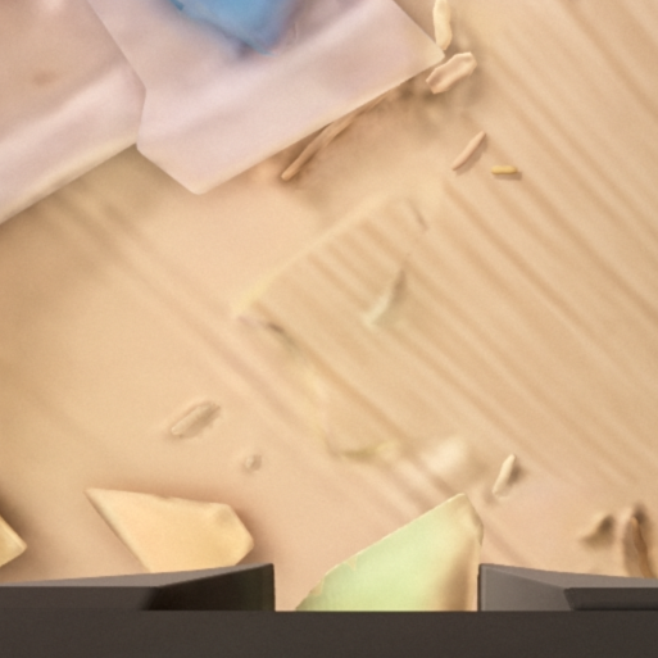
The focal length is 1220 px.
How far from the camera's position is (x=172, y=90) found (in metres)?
0.217

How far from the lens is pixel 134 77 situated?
223 mm

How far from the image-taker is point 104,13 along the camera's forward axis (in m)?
0.207

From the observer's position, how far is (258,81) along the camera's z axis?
216 mm

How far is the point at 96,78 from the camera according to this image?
0.727 feet

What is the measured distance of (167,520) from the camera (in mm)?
266

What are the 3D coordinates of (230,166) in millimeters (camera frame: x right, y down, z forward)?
(-18, -31, 229)

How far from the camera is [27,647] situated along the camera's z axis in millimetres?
104

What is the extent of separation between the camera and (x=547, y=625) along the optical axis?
0.340 ft

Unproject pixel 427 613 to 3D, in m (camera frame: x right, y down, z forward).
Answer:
(0.009, 0.025, 0.105)

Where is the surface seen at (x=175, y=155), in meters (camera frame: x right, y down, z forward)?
(-0.028, -0.032, 0.228)

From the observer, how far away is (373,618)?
0.344ft
